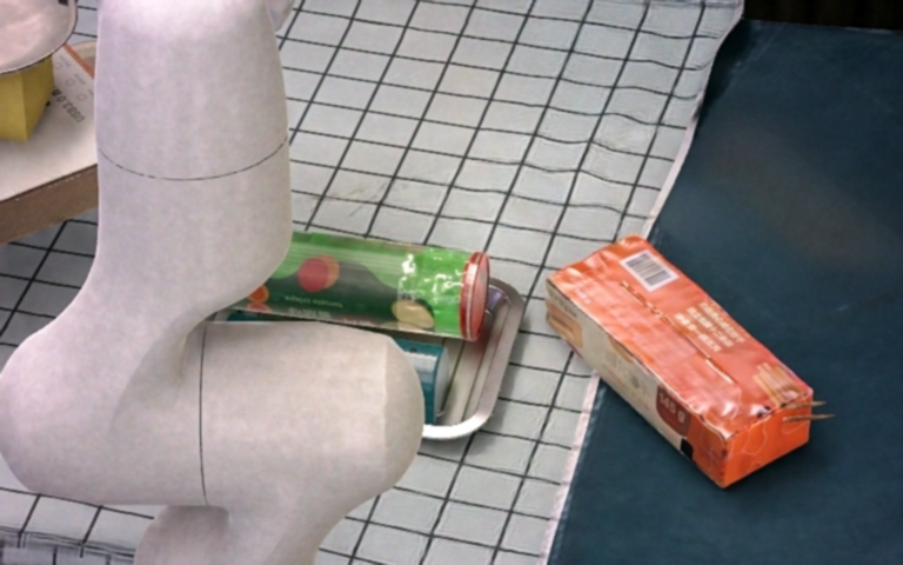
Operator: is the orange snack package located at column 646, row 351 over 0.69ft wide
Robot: No
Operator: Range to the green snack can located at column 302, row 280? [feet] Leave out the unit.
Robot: 8.9
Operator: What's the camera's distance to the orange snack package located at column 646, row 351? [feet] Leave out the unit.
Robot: 8.6
